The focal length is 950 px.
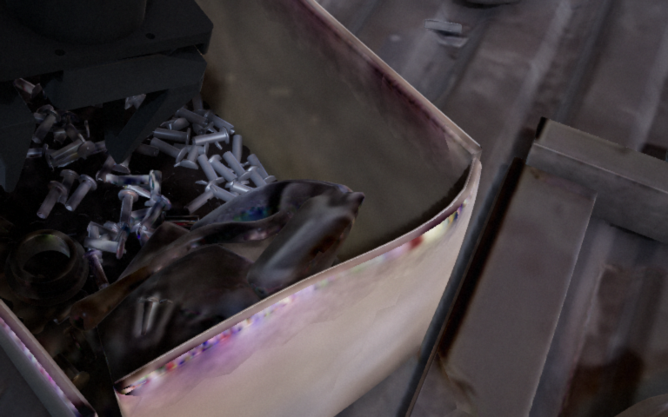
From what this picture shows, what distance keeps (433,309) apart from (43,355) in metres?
0.22

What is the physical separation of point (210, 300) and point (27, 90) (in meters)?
0.21

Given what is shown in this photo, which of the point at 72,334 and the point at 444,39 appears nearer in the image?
the point at 72,334

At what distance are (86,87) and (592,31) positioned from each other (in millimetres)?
459

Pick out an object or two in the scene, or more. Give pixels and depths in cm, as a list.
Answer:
- metal collar [30,242]: 52.9 cm
- rivet [146,178]: 56.7 cm

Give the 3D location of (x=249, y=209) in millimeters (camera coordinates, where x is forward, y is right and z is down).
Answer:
(473, -42, 1)

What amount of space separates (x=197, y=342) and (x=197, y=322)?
0.15 m

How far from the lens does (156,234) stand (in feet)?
1.78

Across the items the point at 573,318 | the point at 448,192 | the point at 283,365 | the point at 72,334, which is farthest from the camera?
the point at 573,318

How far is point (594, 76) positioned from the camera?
0.69 metres

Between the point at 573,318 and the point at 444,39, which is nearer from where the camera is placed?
the point at 573,318

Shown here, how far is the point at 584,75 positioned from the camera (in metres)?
0.69

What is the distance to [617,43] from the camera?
713 millimetres

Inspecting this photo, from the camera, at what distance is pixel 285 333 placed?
1.239 feet

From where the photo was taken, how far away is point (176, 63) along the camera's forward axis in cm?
41.7

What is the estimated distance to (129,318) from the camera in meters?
0.50

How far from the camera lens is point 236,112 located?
1.923ft

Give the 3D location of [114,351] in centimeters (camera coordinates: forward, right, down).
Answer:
(49.3, -11.4, 7.5)
